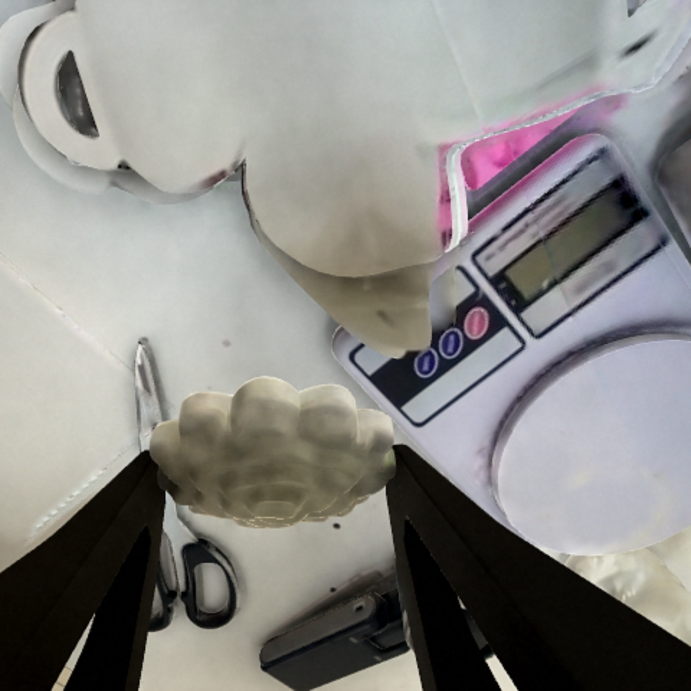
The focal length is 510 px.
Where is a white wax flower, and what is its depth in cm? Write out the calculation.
Pixel: (290, 478)
Opposite edges: (152, 460), (392, 443)
Apparent size = √((392 - 152)² + (460 - 443)²) = 241 px
Real size ≈ 4.4 cm
Distance = focal length × real size / apparent size = 510 × 4.4 / 241 = 9.3 cm
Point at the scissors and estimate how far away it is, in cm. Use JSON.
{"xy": [179, 542], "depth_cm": 30.8}
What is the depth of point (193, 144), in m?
0.172
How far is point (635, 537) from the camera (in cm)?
28.3
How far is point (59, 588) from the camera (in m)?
0.060
